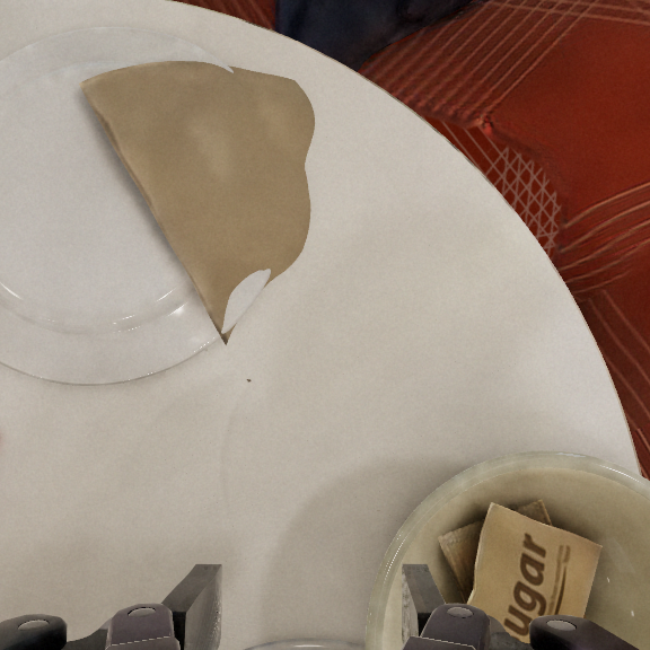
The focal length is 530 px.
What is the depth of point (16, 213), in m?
0.26
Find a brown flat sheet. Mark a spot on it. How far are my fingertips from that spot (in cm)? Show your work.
Where the fingertips would meet: pixel (312, 597), depth ≈ 15.3 cm
Brown flat sheet: pixel (243, 204), depth ≈ 25.8 cm
Forward = object depth − fingertip depth = 25.8 − 15.3 = 10.5 cm
Right of the fingertips ≈ -4.0 cm
Down from the fingertips ≈ -13.8 cm
Distance = √(forward² + right² + down²) = √(10.5² + (-4.0)² + (-13.8)²) = 17.8 cm
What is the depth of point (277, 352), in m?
0.26
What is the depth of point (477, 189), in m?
0.27
